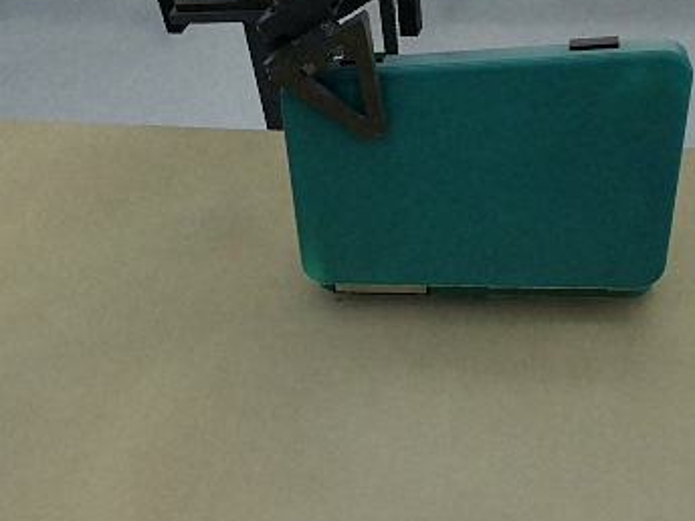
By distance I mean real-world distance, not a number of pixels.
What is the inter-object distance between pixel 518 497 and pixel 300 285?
25.6 centimetres

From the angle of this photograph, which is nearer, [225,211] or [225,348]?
[225,348]

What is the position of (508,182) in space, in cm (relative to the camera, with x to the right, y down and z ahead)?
(10.3, -4.9, 59.7)

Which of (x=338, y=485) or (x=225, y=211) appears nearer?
(x=338, y=485)

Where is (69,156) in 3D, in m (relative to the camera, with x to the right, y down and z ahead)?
(-0.292, -0.109, 0.906)

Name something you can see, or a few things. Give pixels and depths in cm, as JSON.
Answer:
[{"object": "teal container", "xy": [588, 192], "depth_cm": 59.1}]

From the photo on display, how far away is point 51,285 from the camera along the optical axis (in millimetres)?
761

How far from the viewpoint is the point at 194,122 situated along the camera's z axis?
2.284m

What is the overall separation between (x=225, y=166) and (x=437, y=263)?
0.978 feet

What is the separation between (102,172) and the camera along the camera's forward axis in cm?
87.6

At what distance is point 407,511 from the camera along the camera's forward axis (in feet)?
1.820

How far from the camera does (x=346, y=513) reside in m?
0.558

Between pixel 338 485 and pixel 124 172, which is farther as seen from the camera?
pixel 124 172

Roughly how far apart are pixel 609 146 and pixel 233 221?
343 millimetres

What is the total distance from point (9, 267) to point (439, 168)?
1.389ft

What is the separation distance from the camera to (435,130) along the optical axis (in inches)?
23.14

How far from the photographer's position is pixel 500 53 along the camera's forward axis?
57.4 centimetres

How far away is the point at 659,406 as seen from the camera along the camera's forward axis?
0.592m
